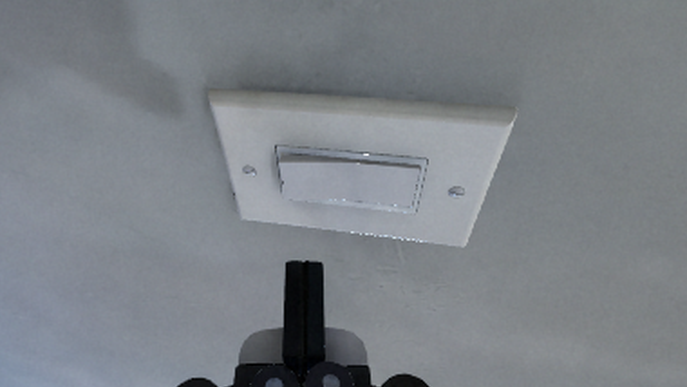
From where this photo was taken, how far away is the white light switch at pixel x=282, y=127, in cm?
In camera coordinates, the white light switch at pixel x=282, y=127 has a depth of 16.7 centimetres.
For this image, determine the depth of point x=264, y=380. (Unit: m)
Point x=264, y=380 has a depth from the camera of 0.097 metres.
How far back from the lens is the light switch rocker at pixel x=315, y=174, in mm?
Along the camera's viewing axis, the light switch rocker at pixel x=315, y=174 is 178 millimetres out.
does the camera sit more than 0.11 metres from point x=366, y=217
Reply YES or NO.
YES
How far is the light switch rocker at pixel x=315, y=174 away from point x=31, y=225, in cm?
The direct distance between the light switch rocker at pixel x=315, y=174 and point x=31, y=225 works out to 23.2 centimetres.
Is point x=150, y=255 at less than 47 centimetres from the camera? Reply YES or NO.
YES
